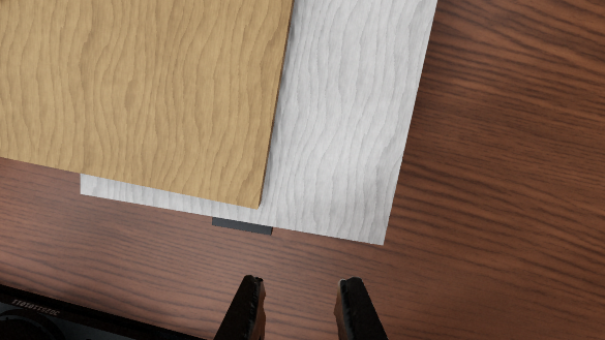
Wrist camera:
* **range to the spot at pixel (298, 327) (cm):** 38.1
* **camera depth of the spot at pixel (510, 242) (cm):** 34.2
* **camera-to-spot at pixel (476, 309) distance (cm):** 36.1
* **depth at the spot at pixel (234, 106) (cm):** 20.1
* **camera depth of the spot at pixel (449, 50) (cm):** 30.7
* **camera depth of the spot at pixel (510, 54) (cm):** 30.4
